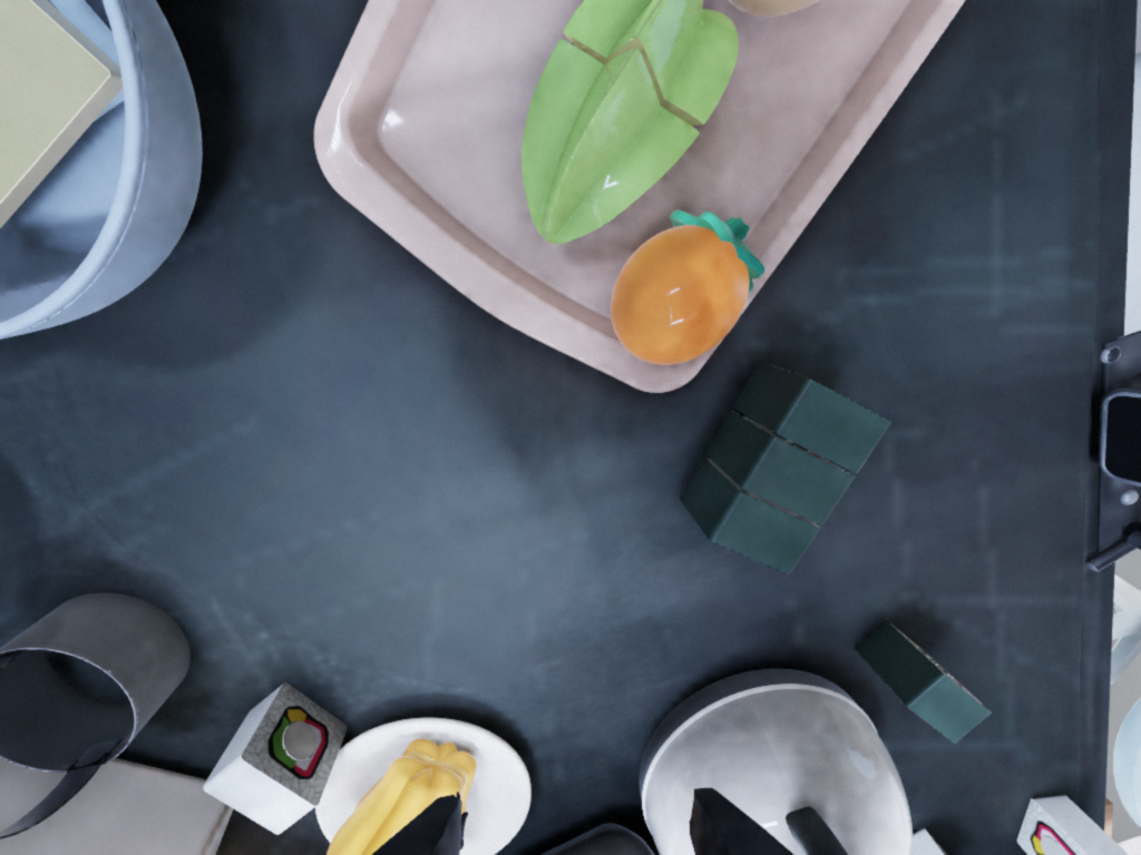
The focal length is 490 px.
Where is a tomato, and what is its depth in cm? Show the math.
Location: (693, 279)
Edge pixels: (625, 348), (748, 226)
Apparent span = sqrt((748 - 625)^2 + (348 - 226)^2) = 173 px
Real span: about 5.5 cm
Distance = focal length * real span / apparent span = 490 * 5.5 / 173 = 15.6 cm
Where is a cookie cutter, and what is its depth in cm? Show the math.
Location: (42, 743)
Edge pixels: (7, 642), (113, 758)
Apparent span = sqrt((113 - 7)^2 + (758 - 642)^2) = 157 px
Real span: about 5.8 cm
Distance = focal length * real span / apparent span = 490 * 5.8 / 157 = 18.1 cm
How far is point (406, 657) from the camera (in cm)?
22.1
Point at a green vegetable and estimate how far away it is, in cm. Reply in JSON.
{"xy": [639, 62], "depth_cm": 12.4}
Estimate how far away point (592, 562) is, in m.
0.216
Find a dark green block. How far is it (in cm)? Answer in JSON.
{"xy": [743, 459], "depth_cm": 17.7}
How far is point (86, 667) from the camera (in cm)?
20.6
